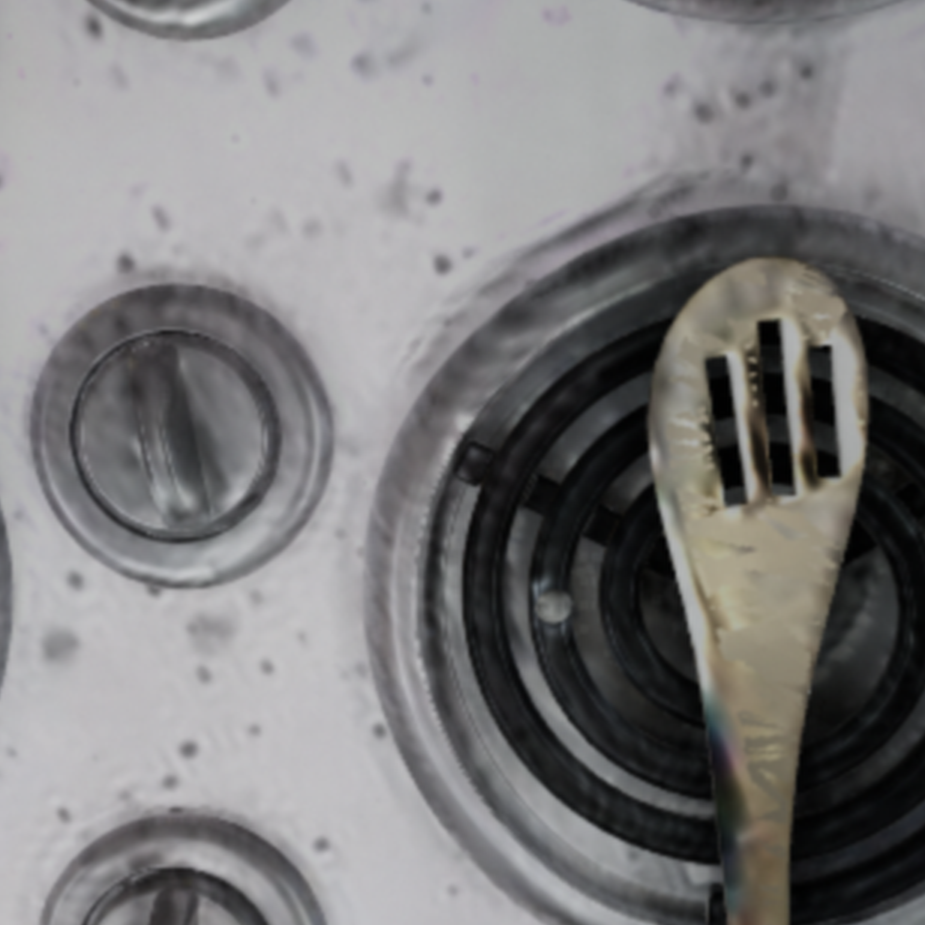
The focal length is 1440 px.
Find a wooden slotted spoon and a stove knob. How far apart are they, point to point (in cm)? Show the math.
Wooden slotted spoon: pixel (752, 644), depth ≈ 23.3 cm
Stove knob: pixel (151, 424), depth ≈ 23.6 cm
Difference across the image ≈ 10.4 cm
Depth difference = 23.6 − 23.3 = 0.3 cm
Total distance = √(difference across the image² + depth difference²) = √(10.4² + 0.3²) = 10.4 cm
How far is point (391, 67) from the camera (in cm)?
25.0
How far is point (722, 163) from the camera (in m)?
0.248
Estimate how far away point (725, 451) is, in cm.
23.5
